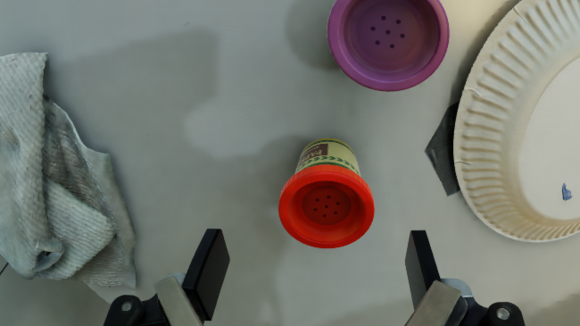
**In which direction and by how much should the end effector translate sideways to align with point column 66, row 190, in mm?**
I'd say 202 millimetres to the left.

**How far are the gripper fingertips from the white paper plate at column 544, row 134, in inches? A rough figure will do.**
Approximately 6 inches.

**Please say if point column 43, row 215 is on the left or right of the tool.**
The answer is left.

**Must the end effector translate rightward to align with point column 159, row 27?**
No

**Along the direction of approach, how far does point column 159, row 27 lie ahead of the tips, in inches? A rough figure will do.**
Roughly 3 inches.

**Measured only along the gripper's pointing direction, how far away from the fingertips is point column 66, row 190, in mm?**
Looks like 39 millimetres.

